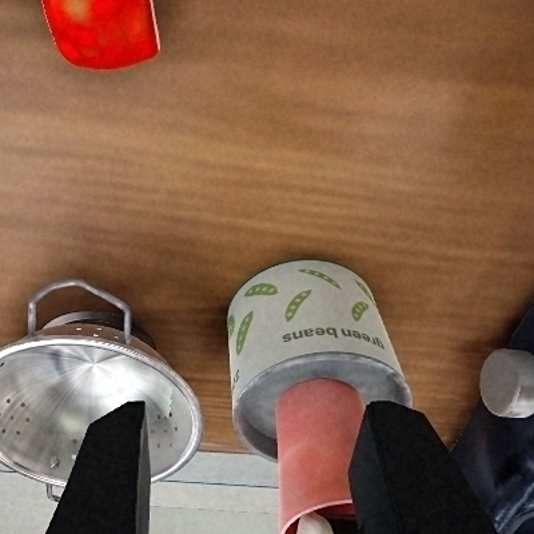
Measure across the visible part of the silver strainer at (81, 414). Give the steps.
Real size ≈ 8.5 cm
Endpoints: (30, 478), (147, 332)
Apparent size = √((147 - 30)² + (478 - 332)²) = 187 px
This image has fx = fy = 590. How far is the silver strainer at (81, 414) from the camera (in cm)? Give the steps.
Distance = focal length × real size / apparent size = 590 × 8.5 / 187 = 26.8 cm
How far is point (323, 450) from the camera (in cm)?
18.8
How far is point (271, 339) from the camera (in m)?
0.209
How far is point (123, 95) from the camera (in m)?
0.197
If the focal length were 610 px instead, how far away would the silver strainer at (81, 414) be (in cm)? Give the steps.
Distance = focal length × real size / apparent size = 610 × 8.5 / 187 = 27.7 cm
